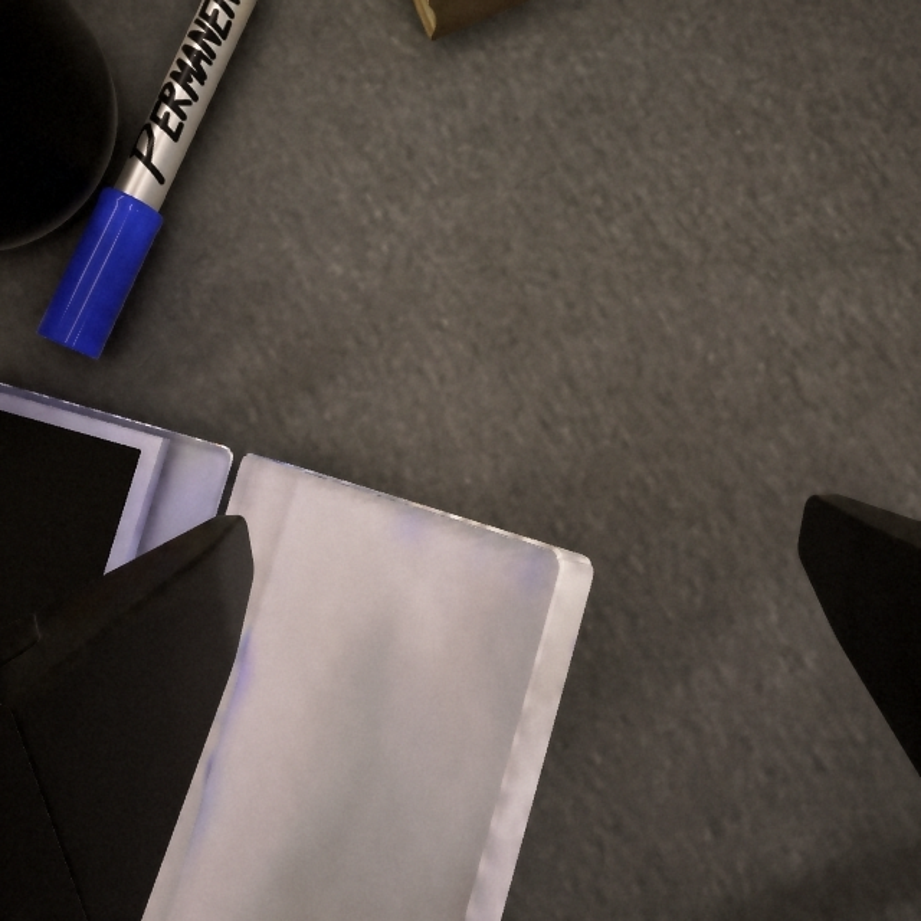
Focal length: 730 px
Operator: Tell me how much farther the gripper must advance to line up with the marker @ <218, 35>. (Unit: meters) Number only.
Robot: 0.14
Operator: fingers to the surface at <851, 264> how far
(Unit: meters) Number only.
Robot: 0.15
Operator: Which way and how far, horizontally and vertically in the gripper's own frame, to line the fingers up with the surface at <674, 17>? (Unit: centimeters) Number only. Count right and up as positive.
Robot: [+5, +9]
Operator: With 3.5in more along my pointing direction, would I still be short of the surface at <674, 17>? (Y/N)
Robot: Y
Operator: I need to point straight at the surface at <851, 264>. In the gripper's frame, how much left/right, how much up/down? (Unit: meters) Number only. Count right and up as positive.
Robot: [+0.10, +0.02]
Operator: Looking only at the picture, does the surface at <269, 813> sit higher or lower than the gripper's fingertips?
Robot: lower
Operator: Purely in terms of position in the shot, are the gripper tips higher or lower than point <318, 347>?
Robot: lower
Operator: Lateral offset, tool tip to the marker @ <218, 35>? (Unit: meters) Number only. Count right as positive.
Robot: -0.07
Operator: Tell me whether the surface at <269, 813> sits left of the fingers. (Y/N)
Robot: Y
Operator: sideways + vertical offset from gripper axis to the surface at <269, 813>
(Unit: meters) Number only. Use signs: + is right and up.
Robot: [-0.05, -0.08]
